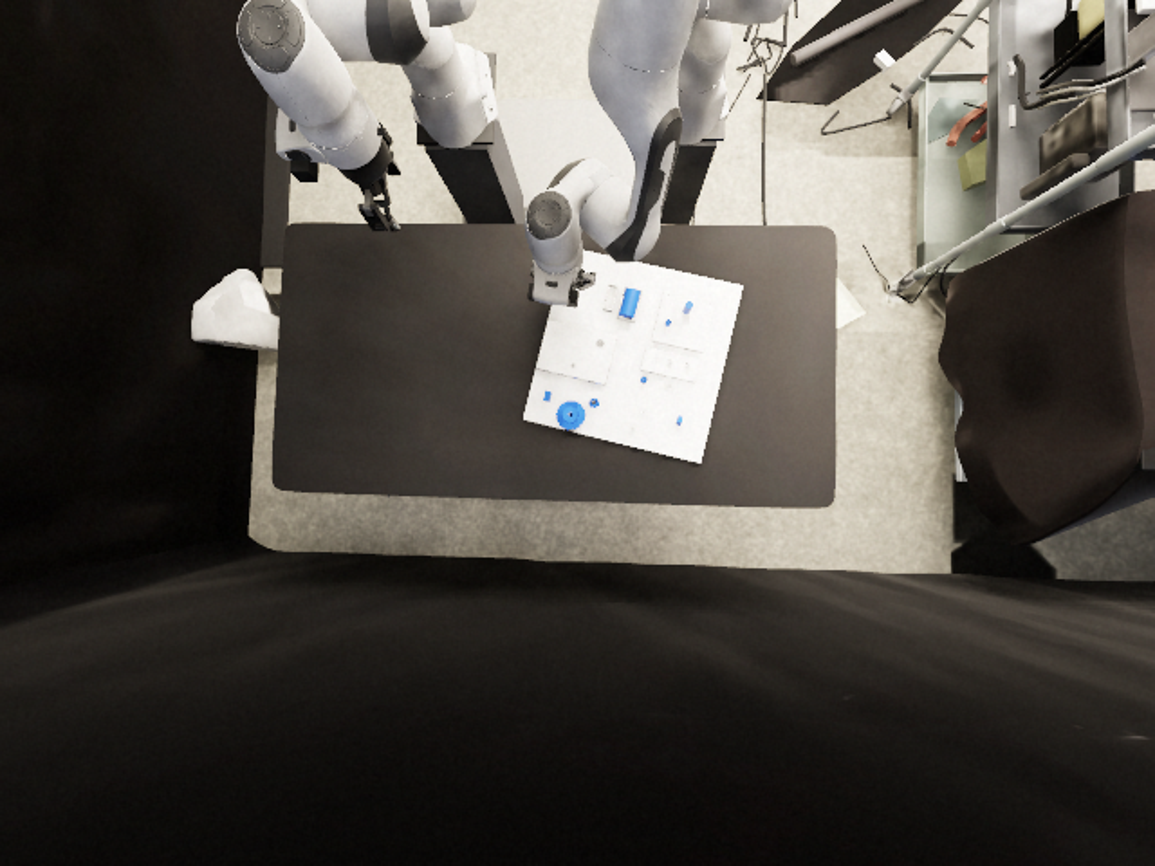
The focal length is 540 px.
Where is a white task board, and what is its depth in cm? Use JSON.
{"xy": [677, 352], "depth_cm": 113.0}
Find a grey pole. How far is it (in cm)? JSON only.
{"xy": [887, 9], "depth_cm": 190.8}
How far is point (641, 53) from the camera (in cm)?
59.3
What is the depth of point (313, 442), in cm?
117.1
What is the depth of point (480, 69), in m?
1.182
